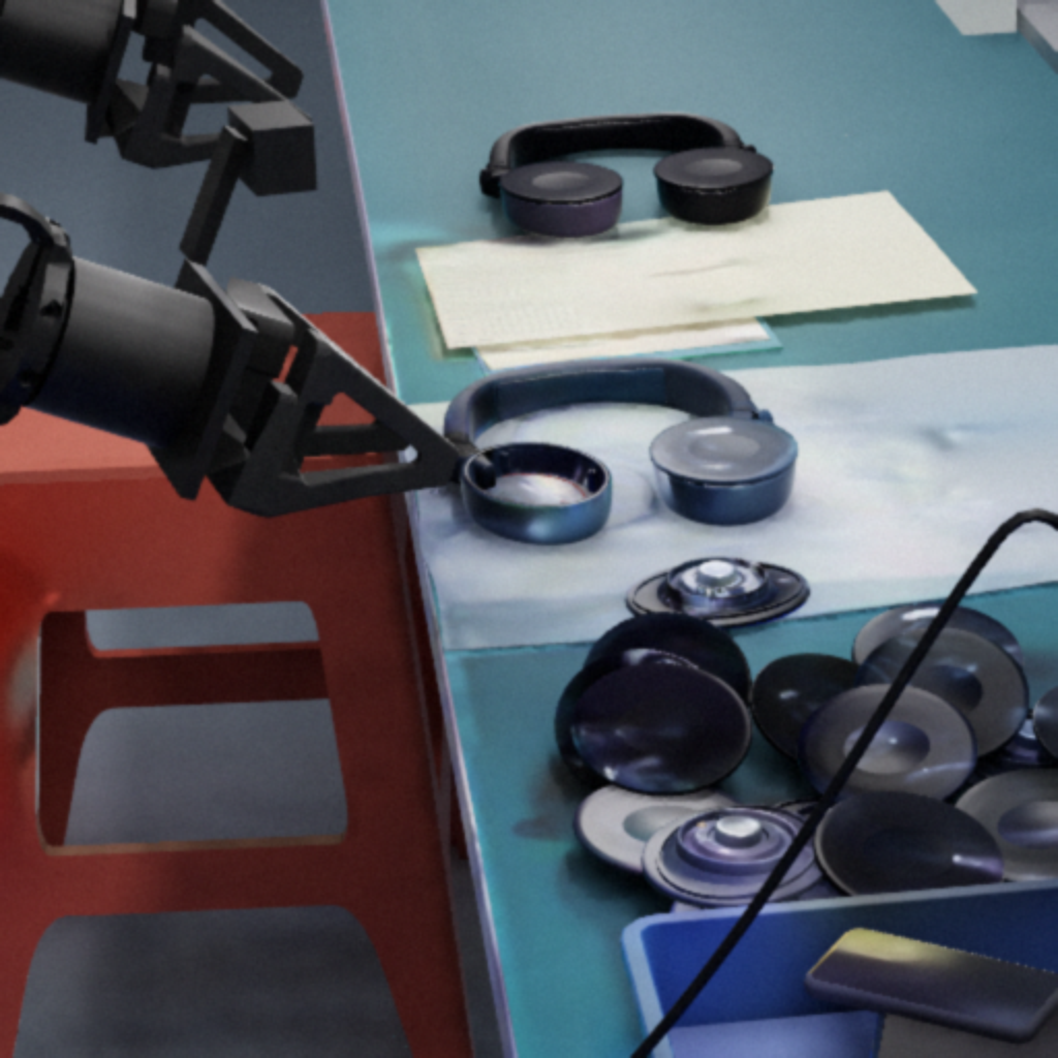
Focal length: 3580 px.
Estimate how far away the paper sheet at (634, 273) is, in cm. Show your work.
True span ≈ 28.3 cm
Edges: (429, 295), (933, 242)
Span in the image = √((933 − 429)² + (295 − 242)²) = 507 px
Distance from the camera = focal length × true span / span in the image = 3580 × 28.3 / 507 = 199.8 cm
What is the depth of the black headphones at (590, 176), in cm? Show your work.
True span ≈ 16.9 cm
Edges: (479, 186), (770, 160)
Span in the image = √((770 − 479)² + (186 − 160)²) = 292 px
Distance from the camera = focal length × true span / span in the image = 3580 × 16.9 / 292 = 207.2 cm
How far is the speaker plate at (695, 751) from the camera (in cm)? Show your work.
True span ≈ 7.0 cm
Edges: (572, 730), (751, 730)
Span in the image = 751 − 572 = 179 px
Distance from the camera = focal length × true span / span in the image = 3580 × 7.0 / 179 = 140.0 cm
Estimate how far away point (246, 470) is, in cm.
127.4
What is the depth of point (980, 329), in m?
1.867
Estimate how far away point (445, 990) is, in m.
2.471
